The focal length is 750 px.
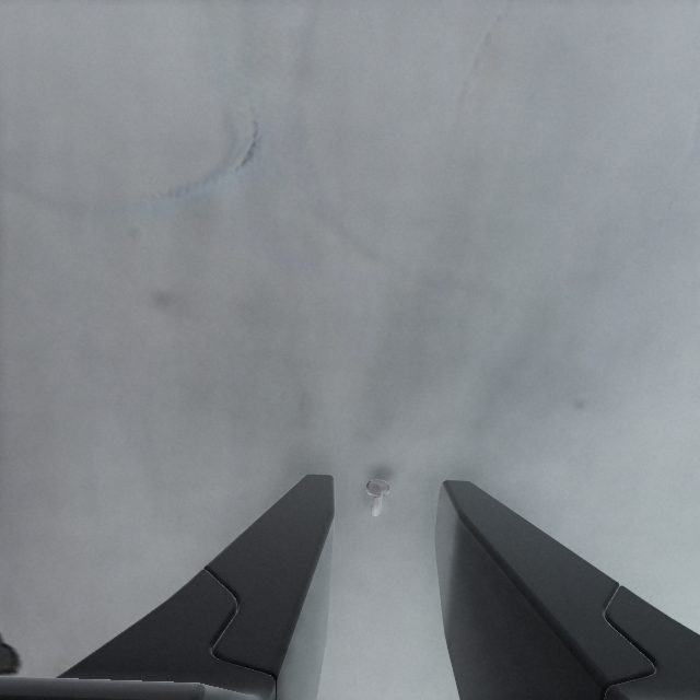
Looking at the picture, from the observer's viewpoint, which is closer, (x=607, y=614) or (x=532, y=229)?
(x=607, y=614)

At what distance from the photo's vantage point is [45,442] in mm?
113

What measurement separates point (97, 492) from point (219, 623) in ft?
0.198

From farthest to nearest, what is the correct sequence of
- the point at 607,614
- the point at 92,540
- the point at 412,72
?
the point at 92,540, the point at 412,72, the point at 607,614

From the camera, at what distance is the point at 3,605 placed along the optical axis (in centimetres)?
12.3

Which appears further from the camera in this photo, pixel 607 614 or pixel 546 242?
pixel 546 242

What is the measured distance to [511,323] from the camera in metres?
0.108

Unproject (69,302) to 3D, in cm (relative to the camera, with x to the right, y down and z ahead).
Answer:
(-3.9, -0.7, 10.6)

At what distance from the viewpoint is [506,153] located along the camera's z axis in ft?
0.330

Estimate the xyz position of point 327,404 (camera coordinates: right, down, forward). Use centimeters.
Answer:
(-0.3, 0.8, 11.2)

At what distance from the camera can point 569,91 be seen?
0.098m

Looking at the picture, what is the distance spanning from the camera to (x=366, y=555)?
0.121 meters

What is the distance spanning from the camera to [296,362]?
0.110 metres

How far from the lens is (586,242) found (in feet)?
0.344

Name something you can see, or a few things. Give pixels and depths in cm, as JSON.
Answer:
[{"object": "tiny screw", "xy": [377, 492], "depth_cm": 11.3}]

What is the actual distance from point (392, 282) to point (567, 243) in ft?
0.081

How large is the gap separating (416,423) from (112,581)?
0.056 meters

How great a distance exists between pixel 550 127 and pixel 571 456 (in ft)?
0.162
